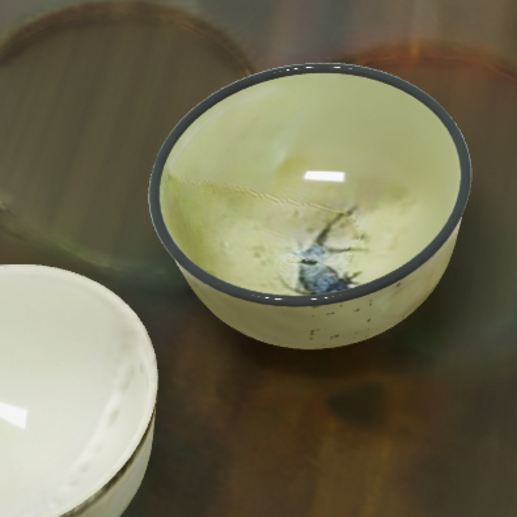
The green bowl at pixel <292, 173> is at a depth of 0.703 m.
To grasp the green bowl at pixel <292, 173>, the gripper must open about 0.114 m.
